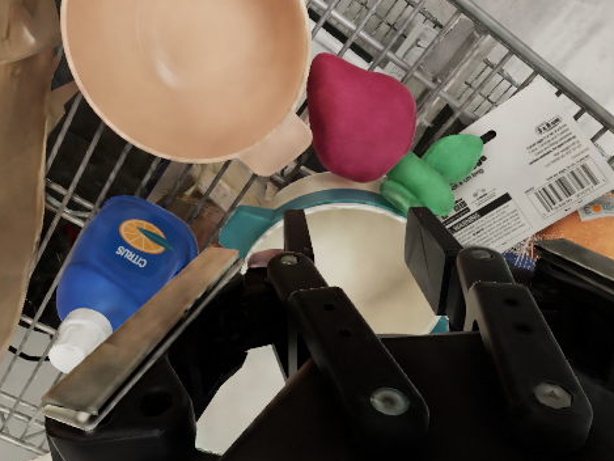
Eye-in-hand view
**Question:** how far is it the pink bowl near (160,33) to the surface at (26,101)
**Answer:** 8.6 centimeters.

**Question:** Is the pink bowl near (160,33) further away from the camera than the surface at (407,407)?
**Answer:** Yep.

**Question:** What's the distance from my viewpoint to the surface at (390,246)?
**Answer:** 34.0 centimeters.

